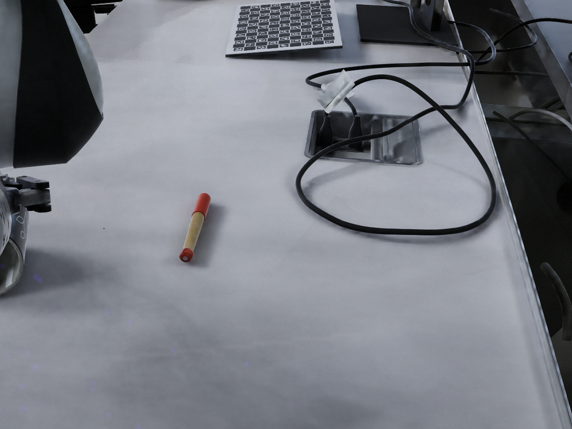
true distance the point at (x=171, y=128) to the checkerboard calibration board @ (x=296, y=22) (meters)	0.497
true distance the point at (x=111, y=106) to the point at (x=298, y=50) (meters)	0.369
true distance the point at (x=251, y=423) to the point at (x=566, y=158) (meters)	0.903
